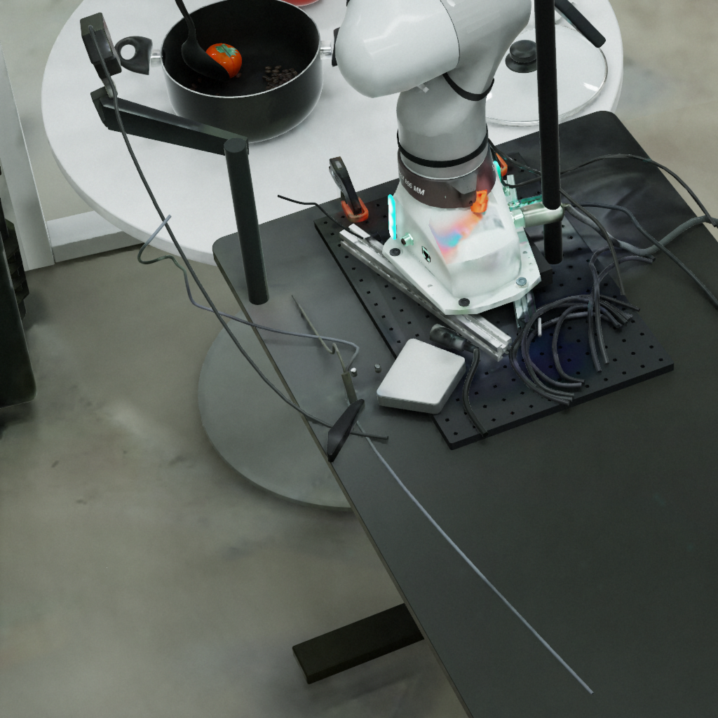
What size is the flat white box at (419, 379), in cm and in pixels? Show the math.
Physical size ~ 8.5 cm
Opposite edges: (393, 363), (448, 398)
Size in pixels = sqrt((448 - 393)**2 + (398 - 363)**2) = 65 px
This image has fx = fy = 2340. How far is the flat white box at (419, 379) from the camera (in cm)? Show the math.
Distance = focal length * physical size / size in pixels = 2340 * 8.5 / 65 = 306.0 cm
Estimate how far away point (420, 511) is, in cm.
277.9
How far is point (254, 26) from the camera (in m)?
3.646
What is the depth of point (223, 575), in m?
3.898
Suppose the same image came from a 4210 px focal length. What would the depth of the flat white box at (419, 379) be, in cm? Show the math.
Distance = focal length * physical size / size in pixels = 4210 * 8.5 / 65 = 550.5 cm
